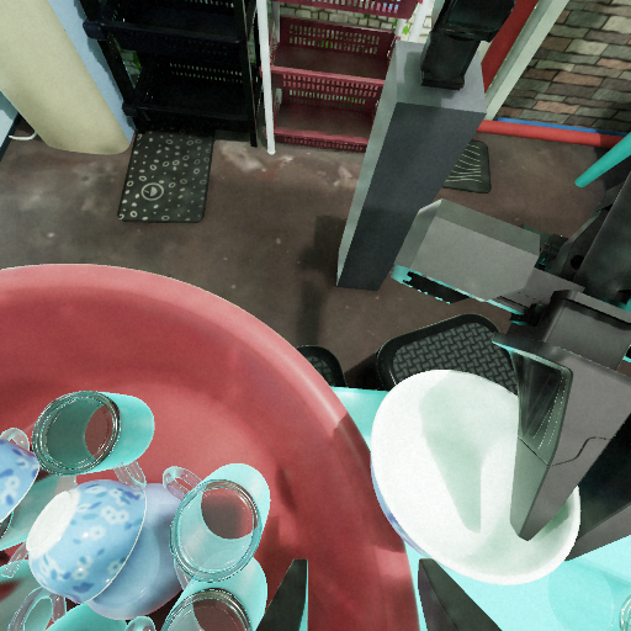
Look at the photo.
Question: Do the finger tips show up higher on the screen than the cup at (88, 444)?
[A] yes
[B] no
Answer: [B]

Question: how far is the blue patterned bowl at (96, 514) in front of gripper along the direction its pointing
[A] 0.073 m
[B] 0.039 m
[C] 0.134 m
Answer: [C]

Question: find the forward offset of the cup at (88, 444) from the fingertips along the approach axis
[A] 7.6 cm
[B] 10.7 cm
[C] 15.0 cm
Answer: [C]

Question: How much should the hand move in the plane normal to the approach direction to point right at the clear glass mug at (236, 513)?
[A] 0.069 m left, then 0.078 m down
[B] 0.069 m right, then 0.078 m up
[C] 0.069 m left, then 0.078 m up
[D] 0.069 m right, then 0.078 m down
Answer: [A]

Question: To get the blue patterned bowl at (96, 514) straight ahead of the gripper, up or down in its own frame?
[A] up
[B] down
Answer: [B]

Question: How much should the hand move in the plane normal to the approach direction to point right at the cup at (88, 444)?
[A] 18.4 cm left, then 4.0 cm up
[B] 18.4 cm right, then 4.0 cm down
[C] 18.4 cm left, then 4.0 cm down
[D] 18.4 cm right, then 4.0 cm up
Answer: [C]

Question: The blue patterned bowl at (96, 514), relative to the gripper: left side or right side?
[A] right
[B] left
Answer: [B]

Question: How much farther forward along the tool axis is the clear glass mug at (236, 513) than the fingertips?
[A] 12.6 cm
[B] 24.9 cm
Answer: [A]

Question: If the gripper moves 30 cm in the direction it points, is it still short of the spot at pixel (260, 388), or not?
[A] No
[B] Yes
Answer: [A]

